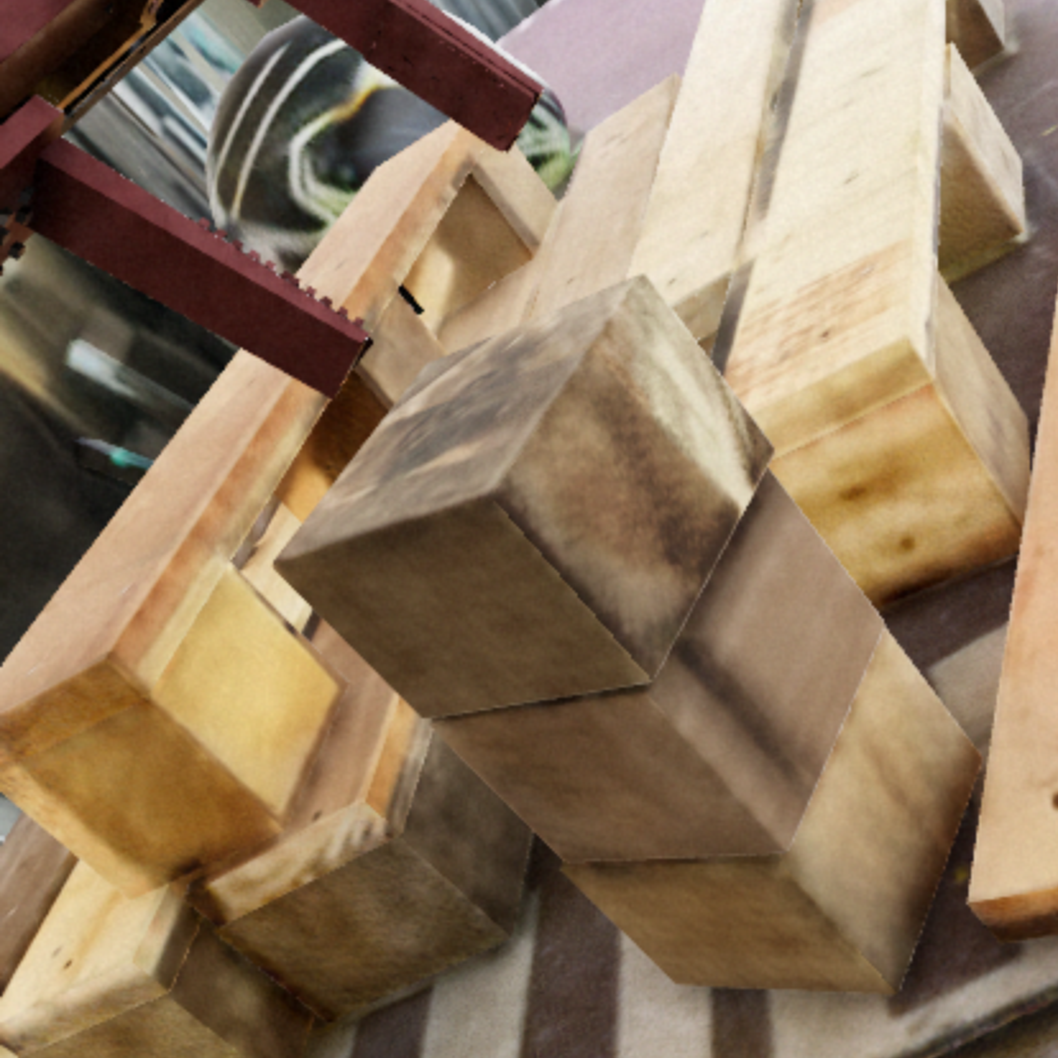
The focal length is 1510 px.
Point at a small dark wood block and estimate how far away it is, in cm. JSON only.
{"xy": [548, 497], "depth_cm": 34.0}
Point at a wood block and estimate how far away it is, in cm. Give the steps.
Position in the image: (877, 767)
Endpoints: (667, 973), (976, 750)
Size in pixels = √((976 − 667)² + (973 − 750)²) = 381 px
Physical size ≈ 11.6 cm
Distance from the camera = focal length × physical size / size in pixels = 1510 × 11.6 / 381 = 46.0 cm
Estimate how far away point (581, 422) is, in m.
0.351
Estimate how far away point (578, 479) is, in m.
0.347
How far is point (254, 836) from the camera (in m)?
0.523
